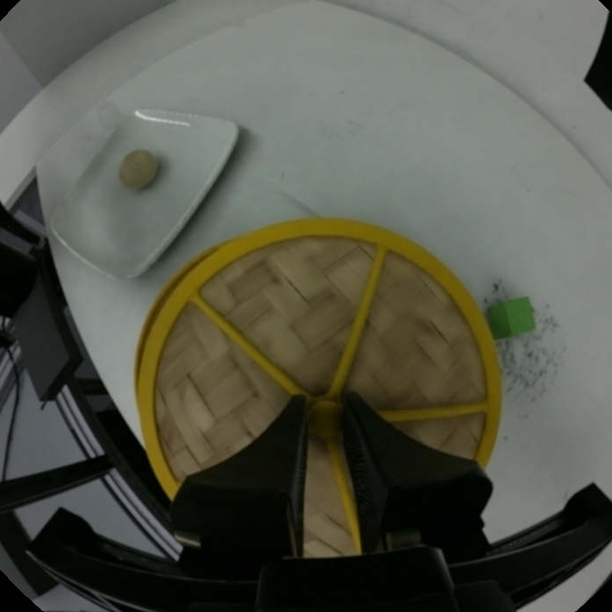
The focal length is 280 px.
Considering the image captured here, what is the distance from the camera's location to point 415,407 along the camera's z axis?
0.124 m

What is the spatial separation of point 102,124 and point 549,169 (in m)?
0.756

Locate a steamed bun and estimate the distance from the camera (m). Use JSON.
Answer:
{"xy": [134, 177], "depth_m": 0.266}

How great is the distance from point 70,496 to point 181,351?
15.69 inches

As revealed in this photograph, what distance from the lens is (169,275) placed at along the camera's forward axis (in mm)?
271

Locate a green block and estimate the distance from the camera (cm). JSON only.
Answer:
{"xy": [515, 311], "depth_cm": 21.2}

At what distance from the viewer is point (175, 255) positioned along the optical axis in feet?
0.903

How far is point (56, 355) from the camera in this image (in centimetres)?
24.1

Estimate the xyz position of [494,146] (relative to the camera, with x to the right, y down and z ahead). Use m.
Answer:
(0.266, -0.222, 0.294)

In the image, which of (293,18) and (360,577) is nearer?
(360,577)

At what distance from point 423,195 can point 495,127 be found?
0.218 meters

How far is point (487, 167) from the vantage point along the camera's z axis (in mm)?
286

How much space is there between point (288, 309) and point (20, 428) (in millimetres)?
532

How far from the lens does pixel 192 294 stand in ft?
0.503

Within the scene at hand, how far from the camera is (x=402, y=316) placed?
0.138 metres

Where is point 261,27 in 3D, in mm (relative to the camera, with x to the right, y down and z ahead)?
(-97, -588, 392)

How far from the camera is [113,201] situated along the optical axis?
0.951ft

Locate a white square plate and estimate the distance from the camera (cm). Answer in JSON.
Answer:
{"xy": [192, 153], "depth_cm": 29.6}

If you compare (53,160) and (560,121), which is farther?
(53,160)

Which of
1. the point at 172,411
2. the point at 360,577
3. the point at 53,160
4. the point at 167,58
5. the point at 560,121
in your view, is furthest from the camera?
the point at 167,58
